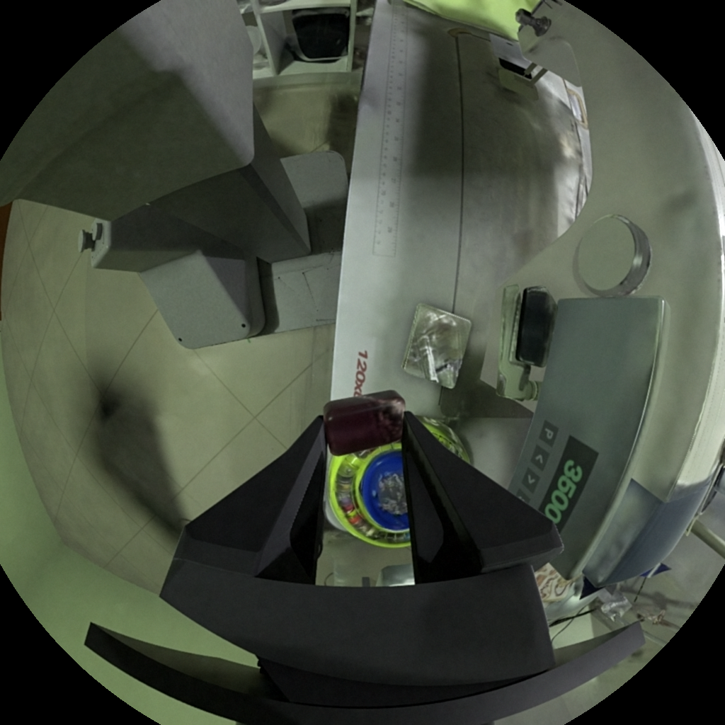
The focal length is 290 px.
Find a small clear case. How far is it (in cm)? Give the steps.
Location: (432, 332)
Opposite edges: (426, 380), (445, 311)
Size in pixels = sqrt((445 - 426)^2 + (380 - 311)^2) = 72 px
True size ≈ 6.5 cm
Distance from the camera = focal length * true size / size in pixels = 290 * 6.5 / 72 = 26.2 cm
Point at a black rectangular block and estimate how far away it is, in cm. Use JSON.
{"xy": [532, 335], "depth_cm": 14.5}
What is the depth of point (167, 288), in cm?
50.7
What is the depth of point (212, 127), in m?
0.110
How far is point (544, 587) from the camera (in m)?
0.262
